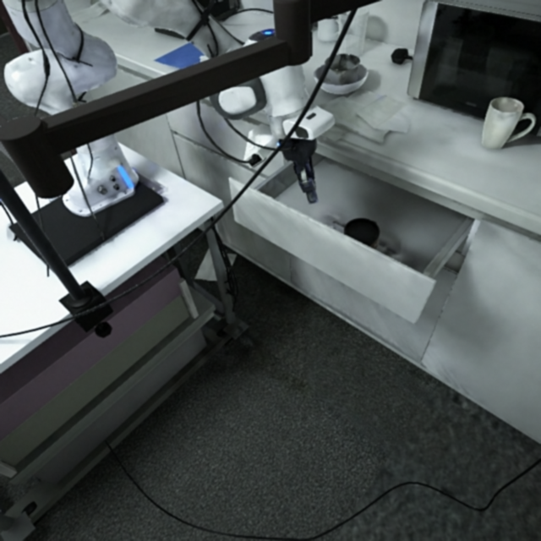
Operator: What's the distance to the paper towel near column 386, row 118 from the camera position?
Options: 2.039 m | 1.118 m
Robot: 1.118 m
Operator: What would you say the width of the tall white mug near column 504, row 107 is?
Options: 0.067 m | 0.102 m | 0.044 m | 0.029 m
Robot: 0.102 m
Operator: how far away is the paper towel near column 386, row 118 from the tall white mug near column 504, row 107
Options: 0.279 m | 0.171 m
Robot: 0.279 m
